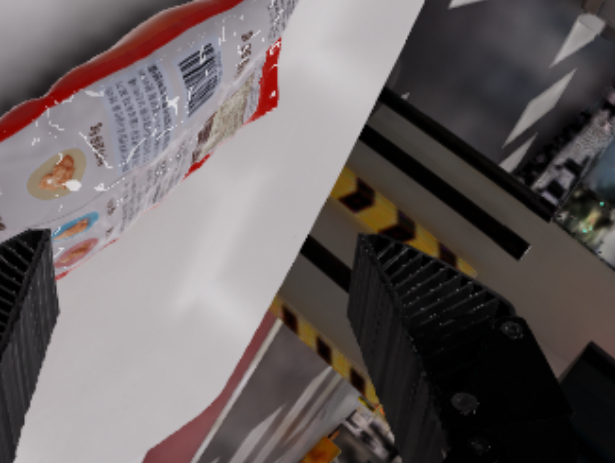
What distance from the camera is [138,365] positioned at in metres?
0.622

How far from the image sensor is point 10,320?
0.139 m

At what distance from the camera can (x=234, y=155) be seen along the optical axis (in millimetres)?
497

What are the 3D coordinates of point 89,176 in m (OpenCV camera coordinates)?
(-0.088, -0.022, 0.287)

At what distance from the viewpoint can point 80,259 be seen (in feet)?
1.206

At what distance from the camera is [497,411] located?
0.128 m

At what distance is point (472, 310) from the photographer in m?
0.156

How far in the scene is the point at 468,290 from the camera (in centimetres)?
16.4

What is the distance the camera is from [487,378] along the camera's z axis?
0.443 ft

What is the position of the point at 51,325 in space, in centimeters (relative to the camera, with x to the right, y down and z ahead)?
(-6.3, 2.4, 17.5)

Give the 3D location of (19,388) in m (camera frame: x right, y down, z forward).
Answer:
(-0.058, 0.033, 0.142)

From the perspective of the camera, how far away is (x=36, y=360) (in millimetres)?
159
